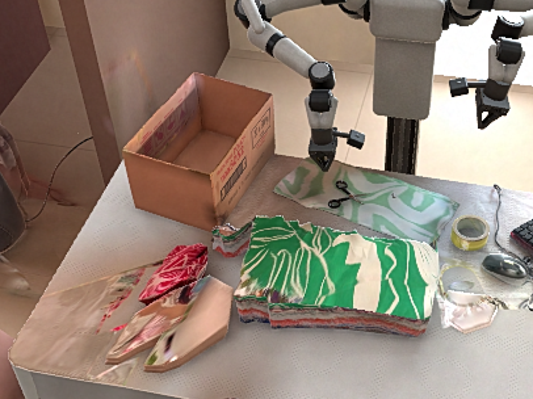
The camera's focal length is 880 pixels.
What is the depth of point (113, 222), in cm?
248.1
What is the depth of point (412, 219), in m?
2.49
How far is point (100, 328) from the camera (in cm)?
221.7
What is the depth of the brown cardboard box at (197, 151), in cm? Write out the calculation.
Real size ~ 46.5 cm
Edges: (153, 213), (245, 85)
Size in the image = sqrt((245 - 153)**2 + (213 - 85)**2) = 158 px
Distance from the camera = focal length * real size / size in the image = 880 * 46.5 / 158 = 259.0 cm
